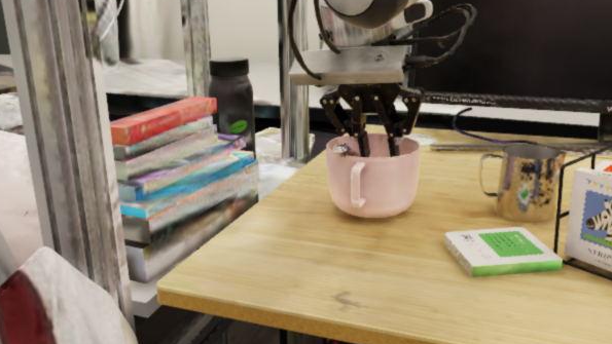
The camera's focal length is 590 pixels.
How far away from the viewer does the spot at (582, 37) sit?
103.4 centimetres.

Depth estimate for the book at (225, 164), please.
88.9 centimetres.

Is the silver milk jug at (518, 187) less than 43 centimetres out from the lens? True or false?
False.

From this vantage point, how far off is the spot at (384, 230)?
74.8 centimetres.

